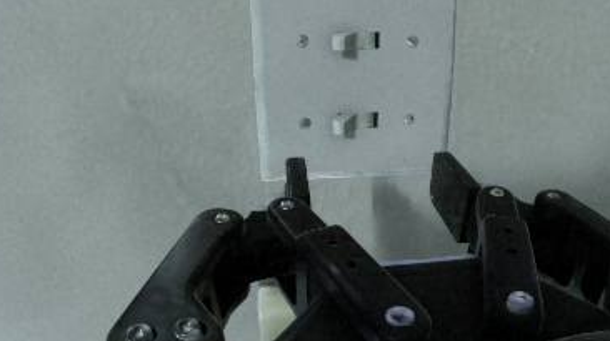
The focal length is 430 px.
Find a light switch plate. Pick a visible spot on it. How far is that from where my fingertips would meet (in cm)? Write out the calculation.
Where the fingertips would meet: pixel (367, 173), depth: about 17.3 cm
Light switch plate: pixel (289, 118), depth: about 23.8 cm
Forward = object depth - fingertip depth = 23.8 - 17.3 = 6.5 cm
Right of the fingertips: about -3.3 cm
Down from the fingertips: about -3.0 cm
Distance = sqrt(forward^2 + right^2 + down^2) = sqrt(6.5^2 + (-3.3)^2 + (-3.0)^2) = 7.9 cm
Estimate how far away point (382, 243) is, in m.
0.28
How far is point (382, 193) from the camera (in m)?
0.26
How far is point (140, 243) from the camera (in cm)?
27.4
